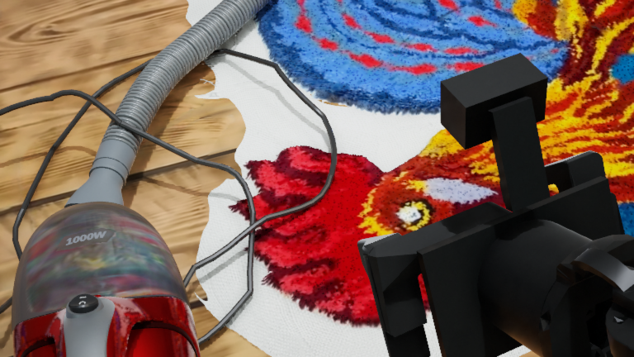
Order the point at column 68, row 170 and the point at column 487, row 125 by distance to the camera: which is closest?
point at column 487, row 125

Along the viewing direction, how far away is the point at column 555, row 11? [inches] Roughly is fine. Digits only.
45

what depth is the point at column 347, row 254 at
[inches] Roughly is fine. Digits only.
36

